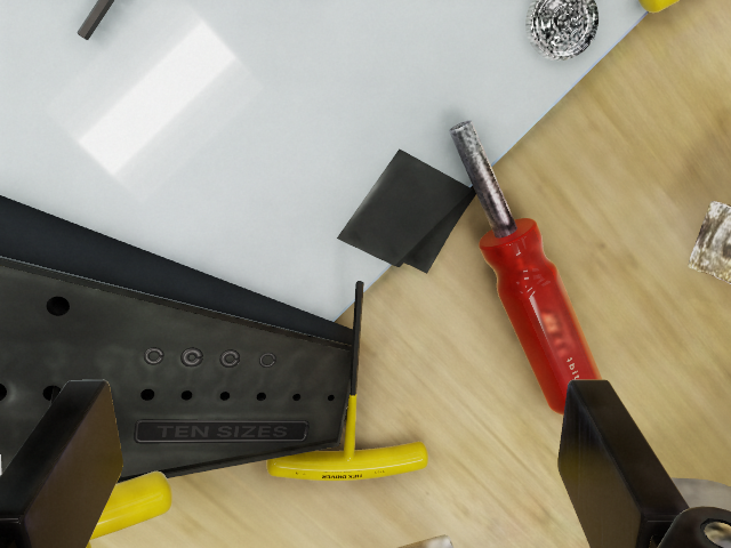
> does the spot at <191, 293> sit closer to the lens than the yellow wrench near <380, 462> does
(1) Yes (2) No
(1)
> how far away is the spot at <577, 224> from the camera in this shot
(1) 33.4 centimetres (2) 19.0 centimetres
(1)
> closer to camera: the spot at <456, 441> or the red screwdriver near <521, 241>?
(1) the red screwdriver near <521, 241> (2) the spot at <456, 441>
(1)
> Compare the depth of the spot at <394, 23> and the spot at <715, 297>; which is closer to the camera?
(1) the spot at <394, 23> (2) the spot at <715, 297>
(1)
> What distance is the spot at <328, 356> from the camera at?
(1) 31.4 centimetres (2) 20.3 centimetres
(1)
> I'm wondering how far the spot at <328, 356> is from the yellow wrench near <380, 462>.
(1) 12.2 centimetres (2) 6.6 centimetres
(2)
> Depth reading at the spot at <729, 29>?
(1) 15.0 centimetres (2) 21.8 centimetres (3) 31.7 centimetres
(3)
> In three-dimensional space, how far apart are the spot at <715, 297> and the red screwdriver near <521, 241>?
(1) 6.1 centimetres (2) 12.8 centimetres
(2)
